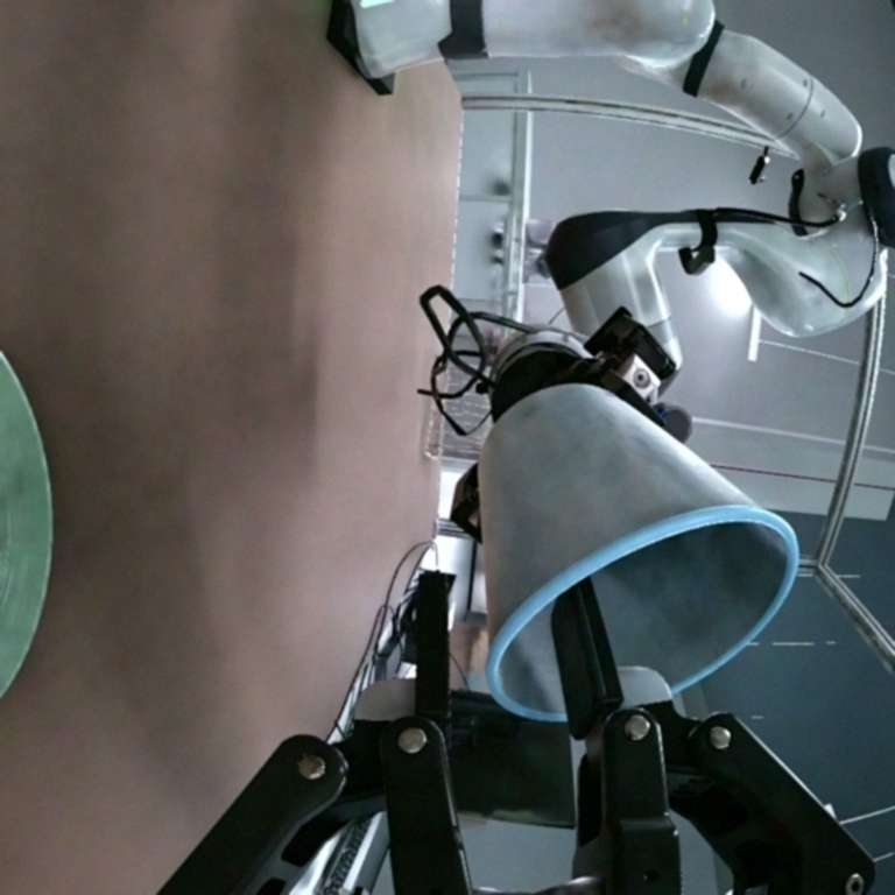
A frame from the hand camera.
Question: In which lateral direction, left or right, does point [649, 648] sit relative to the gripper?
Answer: right

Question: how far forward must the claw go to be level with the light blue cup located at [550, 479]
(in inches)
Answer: 0.7

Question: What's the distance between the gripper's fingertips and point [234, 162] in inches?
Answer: 14.5

